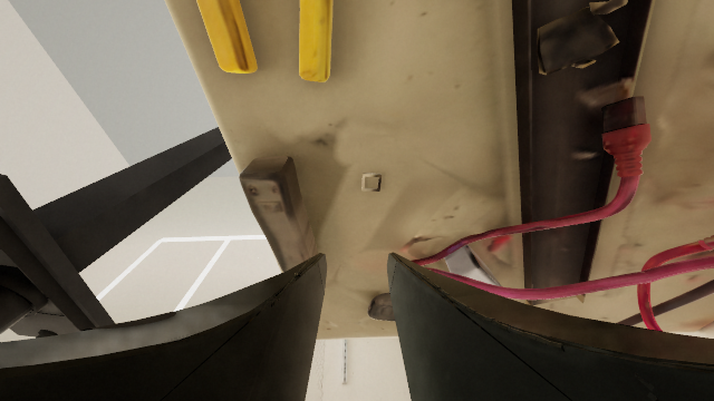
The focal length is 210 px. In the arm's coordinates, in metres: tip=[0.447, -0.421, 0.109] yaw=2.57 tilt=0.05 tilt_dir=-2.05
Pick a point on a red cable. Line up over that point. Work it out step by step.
Red cable: at (632, 133)
Where the gripper would land: (356, 188)
Offset right in the picture ~ 0.134 m
Offset up in the picture ~ 0.046 m
Picture right, in the arm's axes = (cos(yaw), sin(yaw)) = (cos(2.57), sin(2.57)) = (-0.841, 0.541)
Picture up, in the arm's axes = (-sin(yaw), cos(yaw)) = (-0.541, -0.841)
Move = offset right * picture right + offset up * picture up = 0.134 * (-0.841, 0.541) + 0.046 * (-0.541, -0.841) = (-0.138, 0.034) m
New position = tip + move = (0.447, -0.421) + (-0.138, 0.034) = (0.309, -0.387) m
Length of the move = sqrt((-0.138)**2 + 0.034**2) = 0.142 m
Already lined up (within 0.02 m)? 0.142 >= 0.02, so no
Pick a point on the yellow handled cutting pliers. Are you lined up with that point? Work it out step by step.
Yellow handled cutting pliers: at (234, 35)
Where the gripper would land: (356, 188)
Offset right in the picture ~ -0.053 m
Offset up in the picture ~ 0.085 m
Picture right, in the arm's axes = (cos(yaw), sin(yaw)) = (cos(2.57), sin(2.57)) = (-0.841, 0.541)
Picture up, in the arm's axes = (-sin(yaw), cos(yaw)) = (-0.541, -0.841)
Move = offset right * picture right + offset up * picture up = -0.053 * (-0.841, 0.541) + 0.085 * (-0.541, -0.841) = (-0.001, -0.100) m
New position = tip + move = (0.447, -0.421) + (-0.001, -0.100) = (0.446, -0.521) m
Length of the move = sqrt((-0.001)**2 + (-0.100)**2) = 0.100 m
Lined up (within 0.02 m)? 0.100 >= 0.02, so no
